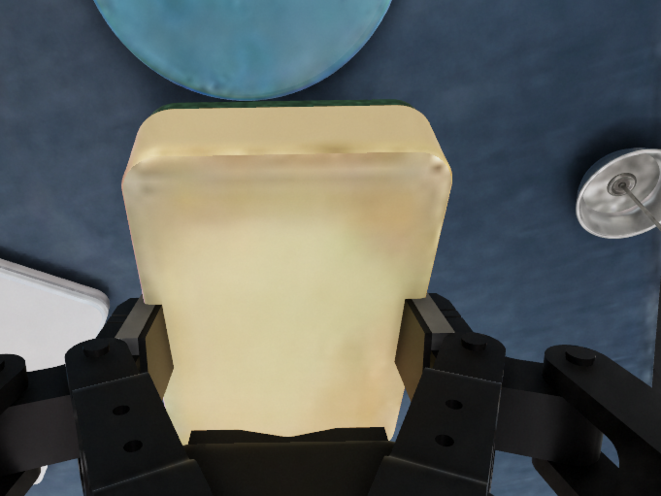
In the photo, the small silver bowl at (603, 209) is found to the right of the gripper.
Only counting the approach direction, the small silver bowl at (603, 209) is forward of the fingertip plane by 105 millimeters.
